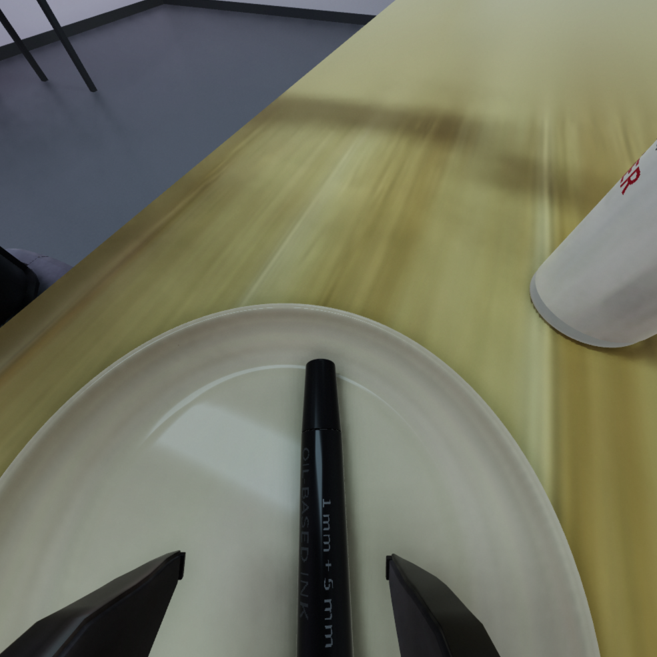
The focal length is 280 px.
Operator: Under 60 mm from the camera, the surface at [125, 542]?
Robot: no
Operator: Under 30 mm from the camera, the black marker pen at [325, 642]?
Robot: no
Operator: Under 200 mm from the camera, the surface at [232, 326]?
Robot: yes
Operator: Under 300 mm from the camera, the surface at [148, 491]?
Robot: yes
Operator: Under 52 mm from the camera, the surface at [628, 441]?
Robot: no
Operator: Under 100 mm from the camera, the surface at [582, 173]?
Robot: no
